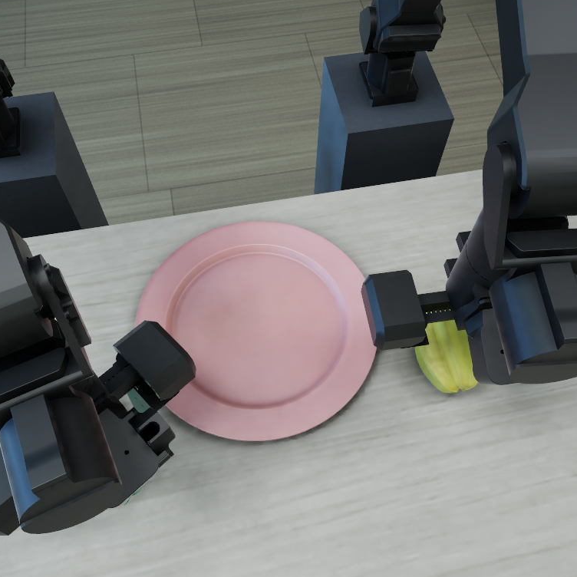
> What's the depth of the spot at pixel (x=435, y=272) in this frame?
700 mm.
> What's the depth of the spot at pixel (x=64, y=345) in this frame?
396 mm.
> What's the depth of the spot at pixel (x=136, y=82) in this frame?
1766 mm.
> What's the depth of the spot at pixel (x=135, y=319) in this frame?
668 mm.
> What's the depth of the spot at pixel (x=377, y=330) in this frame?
506 mm.
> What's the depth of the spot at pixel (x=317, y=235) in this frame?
704 mm.
